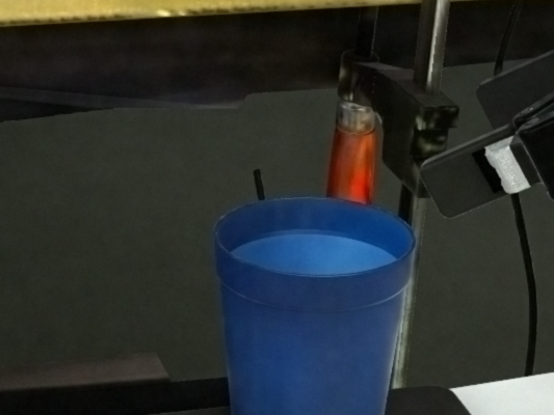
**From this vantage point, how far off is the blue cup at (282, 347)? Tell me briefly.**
101.9 centimeters, roughly.

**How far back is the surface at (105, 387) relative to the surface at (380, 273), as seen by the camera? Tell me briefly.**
Something like 125.1 centimeters.

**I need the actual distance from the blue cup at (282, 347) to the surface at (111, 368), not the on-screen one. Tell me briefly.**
Roughly 128.4 centimeters in a straight line.

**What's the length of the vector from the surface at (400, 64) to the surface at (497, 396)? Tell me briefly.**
25.3 centimeters

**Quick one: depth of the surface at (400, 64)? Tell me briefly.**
About 133.2 centimeters from the camera.

